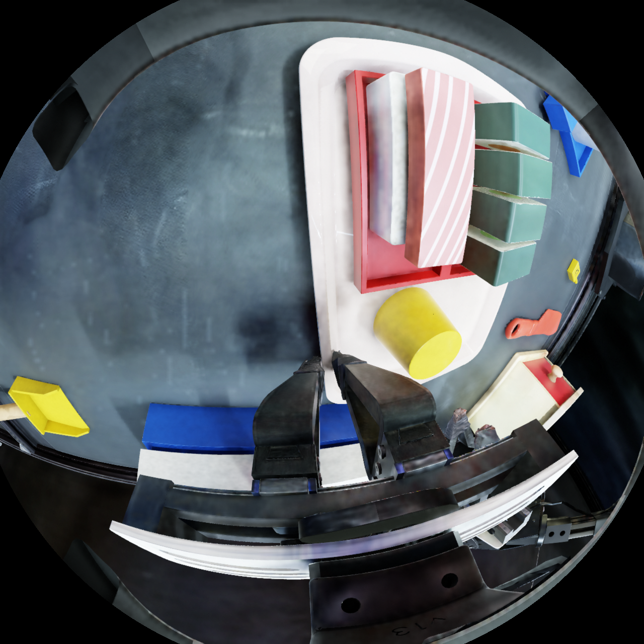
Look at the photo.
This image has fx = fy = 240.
<question>Need depth of the sushi slice at pixel column 538, row 179 from the camera. A rough figure will do.</question>
<answer>I'd estimate 6 cm.</answer>
<question>For this image, determine the depth of the surface at column 553, row 355. A rough figure will do.</question>
<answer>The surface at column 553, row 355 sits about 29 cm away.</answer>
<question>Length of the straight line joining the shovel at pixel column 62, row 408 and the surface at column 138, row 444? A rough figure will do.</question>
<answer>Straight line: 9 cm.</answer>
<question>Depth estimate for the yellow cup at pixel column 426, row 333, please. A rough figure will do.</question>
<answer>Somewhere near 11 cm.</answer>
<question>depth of the shovel at pixel column 62, row 408
A rough figure will do.</question>
<answer>I'd estimate 12 cm.</answer>
<question>Estimate the distance between the camera and the pink rectangular block at pixel column 439, row 158. A rough figure will do.</question>
<answer>Approximately 6 cm.</answer>
<question>Give me the depth of the surface at column 242, row 453. A rough figure will do.</question>
<answer>14 cm.</answer>
